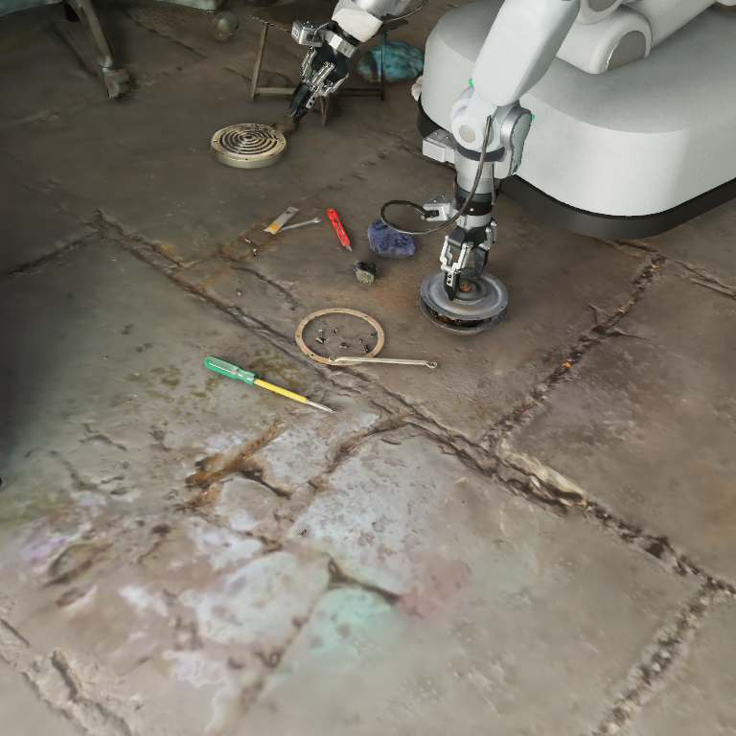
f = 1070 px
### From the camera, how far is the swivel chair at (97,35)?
Approx. 2.21 meters.

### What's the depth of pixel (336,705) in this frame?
Approx. 1.20 meters.

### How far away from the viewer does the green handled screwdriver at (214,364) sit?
Approx. 1.58 meters.

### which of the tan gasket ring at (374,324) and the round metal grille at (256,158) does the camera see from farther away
The round metal grille.

